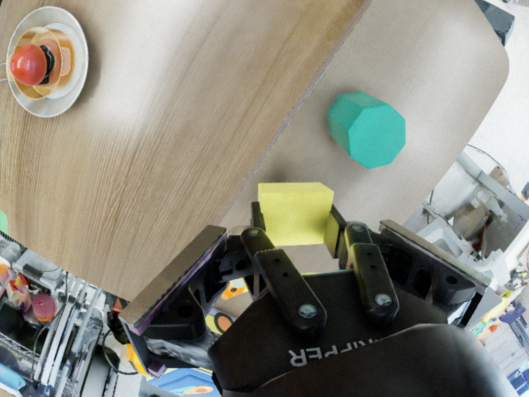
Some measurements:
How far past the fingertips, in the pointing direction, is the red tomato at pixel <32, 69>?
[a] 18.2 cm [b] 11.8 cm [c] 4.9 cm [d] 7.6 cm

d

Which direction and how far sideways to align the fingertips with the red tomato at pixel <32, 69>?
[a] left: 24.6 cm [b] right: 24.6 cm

a

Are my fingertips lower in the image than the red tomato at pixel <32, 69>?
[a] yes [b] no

a

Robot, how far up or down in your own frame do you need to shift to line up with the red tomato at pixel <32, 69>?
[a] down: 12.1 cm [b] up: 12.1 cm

b

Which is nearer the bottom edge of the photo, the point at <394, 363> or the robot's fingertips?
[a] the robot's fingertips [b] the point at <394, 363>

b

